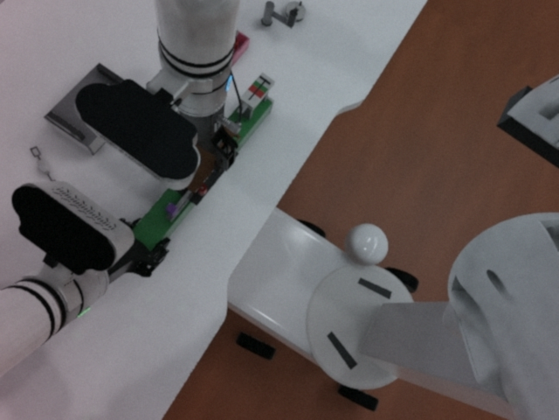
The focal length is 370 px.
> what is distance of the crank located at x=266, y=21 to the camera
Answer in meters. Round it. Tell me briefly.
Looks like 0.68m.
> I'm trying to figure out how much farther back pixel x=313, y=350 is than pixel x=218, y=225. Any idea in meters? Round it. Tell me briefly.
I'd say 0.39m.
> Estimate the camera's range to pixel x=337, y=122. Answer in meters. Round it. Tell me briefly.
1.52m or so.
> how far away is pixel x=93, y=259 from the camera in this shot
Answer in meters. Round it. Tell me briefly.
I'd estimate 0.31m.
> Estimate, in the real 3D scene, the distance from the crank located at x=266, y=21 to pixel x=210, y=120. Answer in meters. Round it. Tell me briefly.
Roughly 0.40m in a straight line.
